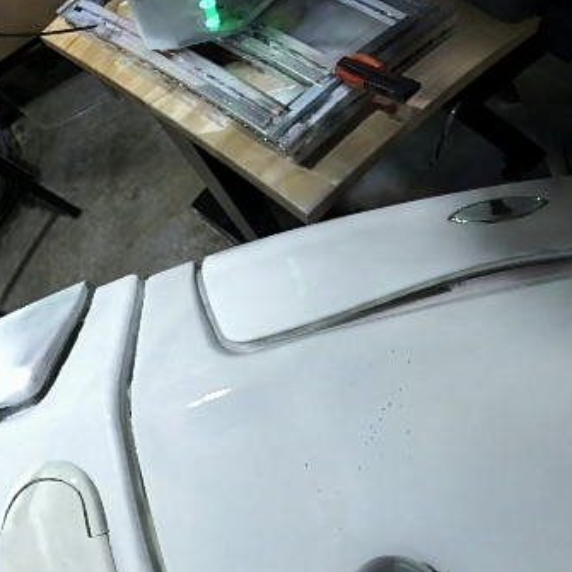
**I'd like the distance from the camera to the white appliance at 297,263. Measure in centimeters.**
About 43.8 centimeters

**Give an estimate of the distance between the surface at 303,560 and the white appliance at 297,263. Measure in centimeters.**
About 24.1 centimeters

**How far is the surface at 545,9 from where the picture was taken in centimeters?**
About 50.1 centimeters

**What's the depth of the surface at 475,149 in this frame in centimeters?**
About 137.4 centimeters

**How far is the surface at 134,410 to the surface at 501,465 in centimeters?**
About 28.4 centimeters

**So how far is the surface at 400,195 from the surface at 475,149 in centimeters?**
About 26.8 centimeters

**Give the depth of the surface at 400,195 relative to the camera. Measure in centimeters.**
About 137.3 centimeters

**The surface at 499,538 closer than 20 centimeters to the lens?**
No

